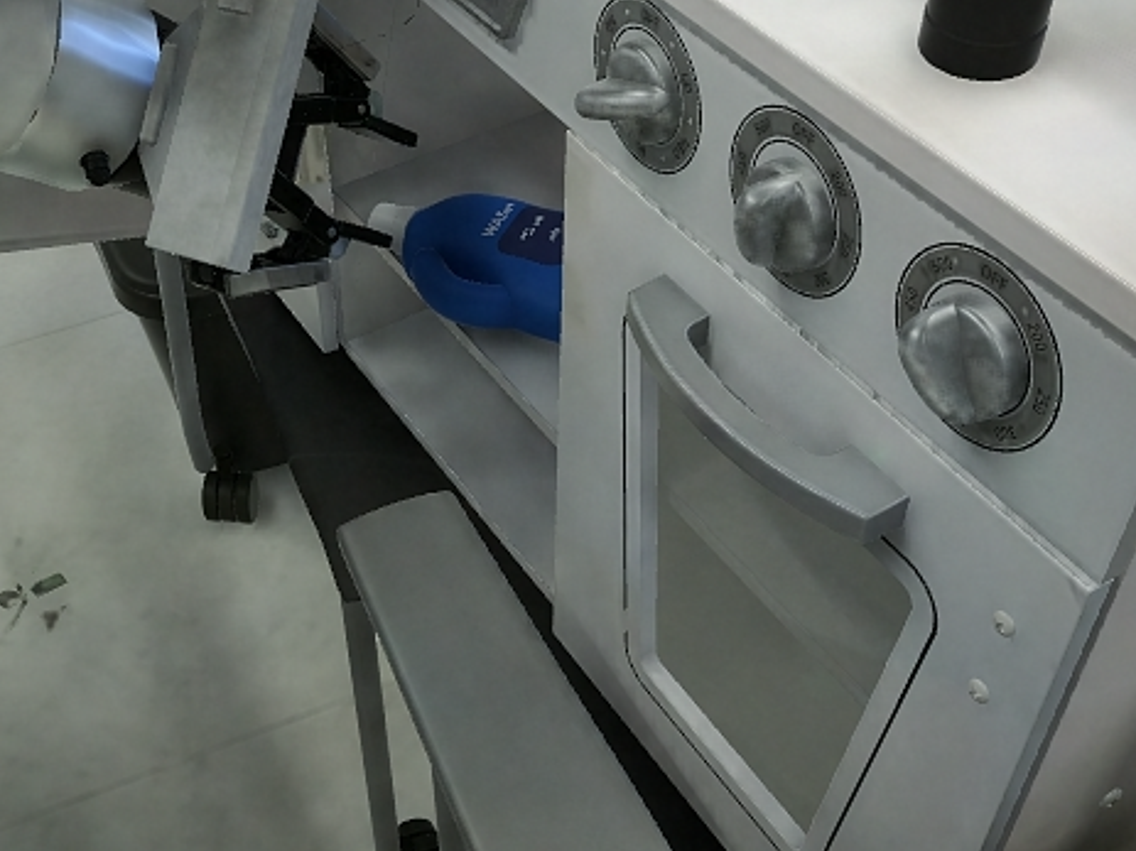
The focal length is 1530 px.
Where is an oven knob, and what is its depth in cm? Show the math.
Pixel: (774, 209)
Opposite edges: (783, 157), (783, 271)
Size in pixels = 271 - 157 = 114 px
Actual size ≈ 3.3 cm
Distance = focal length · actual size / size in pixels = 1530 · 3.3 / 114 = 44.3 cm
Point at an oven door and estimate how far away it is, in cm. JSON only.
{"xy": [857, 582], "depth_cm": 51.6}
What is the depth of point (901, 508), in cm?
45.7
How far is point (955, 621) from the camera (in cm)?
45.9
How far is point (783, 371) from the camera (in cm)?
48.9
